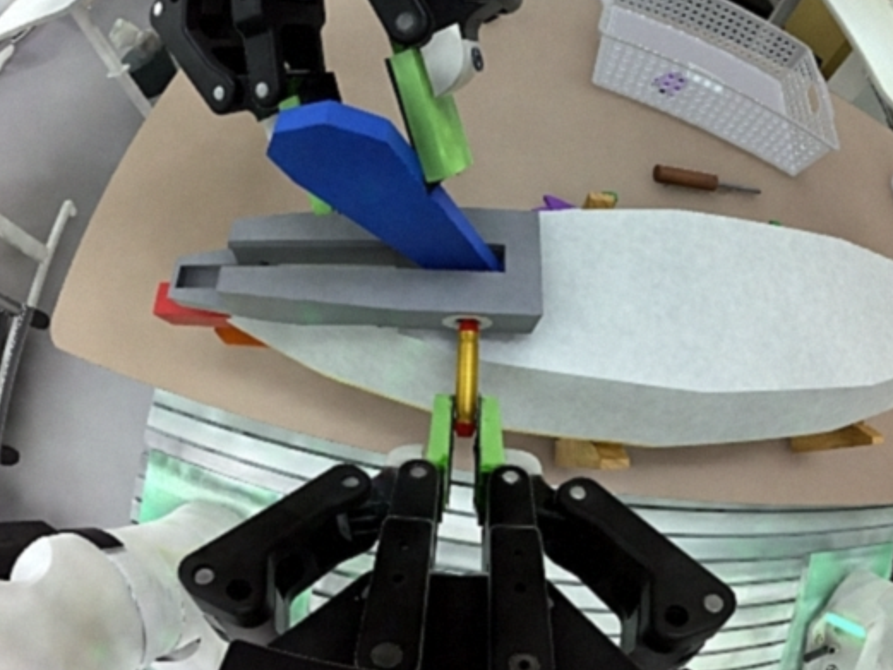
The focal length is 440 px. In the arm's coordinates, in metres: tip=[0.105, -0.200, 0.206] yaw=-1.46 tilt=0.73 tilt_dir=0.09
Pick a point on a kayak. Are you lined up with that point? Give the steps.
Kayak: at (595, 333)
Going straight down, the gripper lands at: (456, 434)
Offset right in the picture: about 0.054 m
Offset up in the picture: about 0.038 m
Picture right, in the arm's axes = (cos(yaw), sin(yaw)) = (cos(-1.46), sin(-1.46)) = (0.111, -0.994)
Picture up, in the arm's axes = (-sin(yaw), cos(yaw)) = (0.994, 0.111)
Move = offset right * picture right + offset up * picture up = 0.054 * (0.111, -0.994) + 0.038 * (0.994, 0.111) = (0.044, -0.049) m
Target = tip + move = (0.105, -0.200) + (0.044, -0.049) = (0.149, -0.249) m
Length of the move = sqrt(0.044^2 + (-0.049)^2) = 0.066 m
Lined up (within 0.02 m)? 0.066 >= 0.02, so no
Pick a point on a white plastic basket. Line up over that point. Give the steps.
White plastic basket: at (638, 45)
Going straight down, the gripper lands at: (456, 434)
Offset right in the picture: about 0.148 m
Offset up in the picture: about 0.340 m
Picture right, in the arm's axes = (cos(yaw), sin(yaw)) = (cos(-1.46), sin(-1.46)) = (0.111, -0.994)
Picture up, in the arm's axes = (-sin(yaw), cos(yaw)) = (0.994, 0.111)
Move = offset right * picture right + offset up * picture up = 0.148 * (0.111, -0.994) + 0.340 * (0.994, 0.111) = (0.354, -0.109) m
Target = tip + move = (0.105, -0.200) + (0.354, -0.109) = (0.459, -0.309) m
Length of the move = sqrt(0.354^2 + (-0.109)^2) = 0.370 m
Lined up before moving (within 0.02 m)? 0.370 >= 0.02, so no
